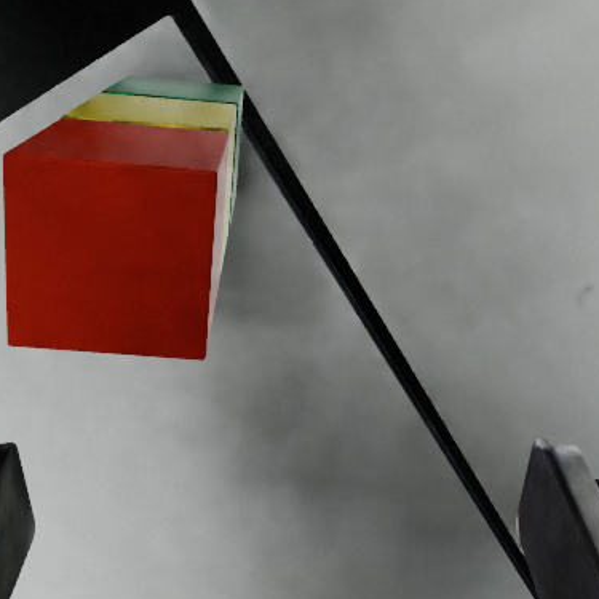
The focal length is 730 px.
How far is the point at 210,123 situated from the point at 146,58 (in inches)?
3.94

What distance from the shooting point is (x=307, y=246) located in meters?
0.334

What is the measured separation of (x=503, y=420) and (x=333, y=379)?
0.089 metres

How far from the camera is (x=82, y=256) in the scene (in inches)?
6.85

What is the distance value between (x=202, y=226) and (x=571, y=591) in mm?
105

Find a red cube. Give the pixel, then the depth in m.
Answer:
(107, 190), 0.168 m

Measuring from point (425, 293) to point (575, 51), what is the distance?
0.408 ft

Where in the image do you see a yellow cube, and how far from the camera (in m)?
[174,112], 0.229 m

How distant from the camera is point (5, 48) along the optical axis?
978 millimetres

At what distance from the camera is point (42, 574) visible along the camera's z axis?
404 millimetres

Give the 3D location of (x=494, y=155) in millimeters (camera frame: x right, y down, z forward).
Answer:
(86, -64, 319)

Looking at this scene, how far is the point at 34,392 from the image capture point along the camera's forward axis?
35.9cm

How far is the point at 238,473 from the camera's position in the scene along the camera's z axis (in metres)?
0.382

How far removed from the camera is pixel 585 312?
1.154ft

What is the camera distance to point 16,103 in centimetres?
100.9

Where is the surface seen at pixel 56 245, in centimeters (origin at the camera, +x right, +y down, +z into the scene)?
(-5.8, -1.3, 17.3)
